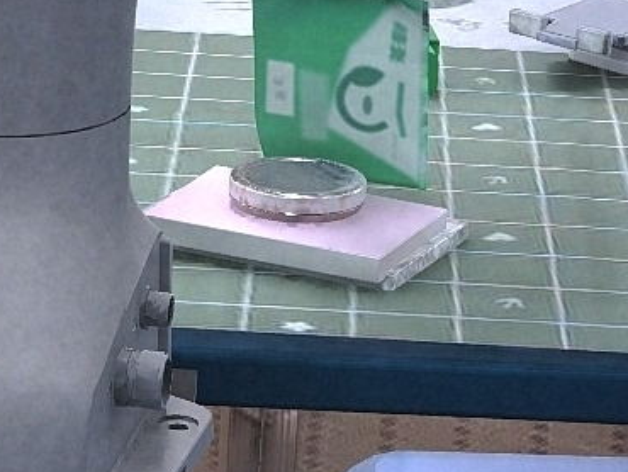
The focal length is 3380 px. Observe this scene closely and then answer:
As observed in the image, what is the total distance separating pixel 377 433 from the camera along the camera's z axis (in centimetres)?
260.1

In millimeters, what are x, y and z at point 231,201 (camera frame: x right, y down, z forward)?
(-40, -17, 1646)

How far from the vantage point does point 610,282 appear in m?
1.618

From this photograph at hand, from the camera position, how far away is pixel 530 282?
1611 millimetres

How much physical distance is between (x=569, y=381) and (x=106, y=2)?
319mm

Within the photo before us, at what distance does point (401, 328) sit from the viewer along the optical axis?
1.539m

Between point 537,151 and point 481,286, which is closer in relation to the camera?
point 481,286

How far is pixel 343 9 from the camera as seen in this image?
1661 mm

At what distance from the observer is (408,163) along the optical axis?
1680 mm

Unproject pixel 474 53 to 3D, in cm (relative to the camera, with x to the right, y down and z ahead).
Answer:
(9.5, -10.8, 201.1)

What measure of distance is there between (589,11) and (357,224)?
16.25 inches

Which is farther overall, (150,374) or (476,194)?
(476,194)

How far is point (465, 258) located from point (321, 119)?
10.7 cm

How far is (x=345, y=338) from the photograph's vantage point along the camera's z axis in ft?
5.002

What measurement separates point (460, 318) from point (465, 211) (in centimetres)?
16.4

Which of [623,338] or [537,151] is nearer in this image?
[623,338]

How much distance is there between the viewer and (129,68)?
1.339m
